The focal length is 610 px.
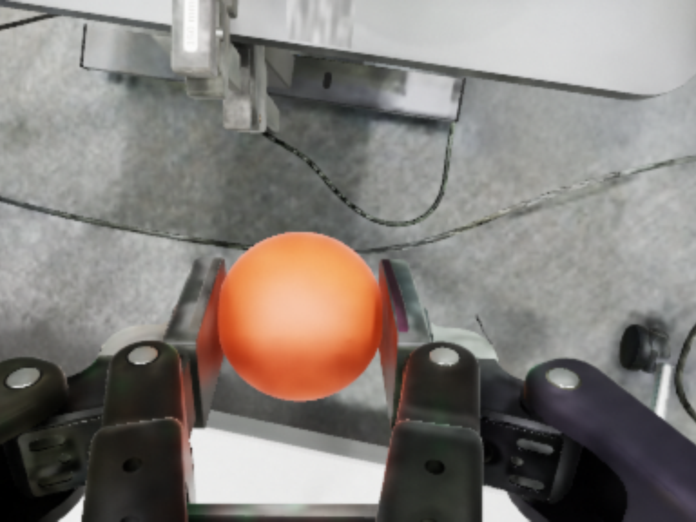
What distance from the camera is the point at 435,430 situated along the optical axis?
8.3 centimetres

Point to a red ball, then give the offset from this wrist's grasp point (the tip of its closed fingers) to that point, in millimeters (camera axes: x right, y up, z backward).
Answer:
(294, 332), offset (1, -7, 26)

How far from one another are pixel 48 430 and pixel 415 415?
5.9 cm

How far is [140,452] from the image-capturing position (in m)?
0.077

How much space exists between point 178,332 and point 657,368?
1005 millimetres

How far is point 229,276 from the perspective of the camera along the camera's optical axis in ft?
0.447

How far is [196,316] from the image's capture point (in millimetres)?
118

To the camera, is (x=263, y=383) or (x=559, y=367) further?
(x=263, y=383)

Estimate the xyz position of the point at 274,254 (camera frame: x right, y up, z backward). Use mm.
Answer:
(-16, 1, -131)

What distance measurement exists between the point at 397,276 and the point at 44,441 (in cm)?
7.6

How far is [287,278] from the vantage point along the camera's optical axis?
0.127m

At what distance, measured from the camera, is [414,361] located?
0.341 feet

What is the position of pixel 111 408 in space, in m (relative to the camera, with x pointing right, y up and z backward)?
(-0.036, -0.022, -0.090)

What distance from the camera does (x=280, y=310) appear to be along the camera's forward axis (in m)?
0.125

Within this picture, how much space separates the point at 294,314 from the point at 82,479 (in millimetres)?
49

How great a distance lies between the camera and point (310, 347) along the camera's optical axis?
0.411ft

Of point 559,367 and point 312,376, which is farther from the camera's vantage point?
point 312,376

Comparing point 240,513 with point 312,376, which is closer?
point 240,513
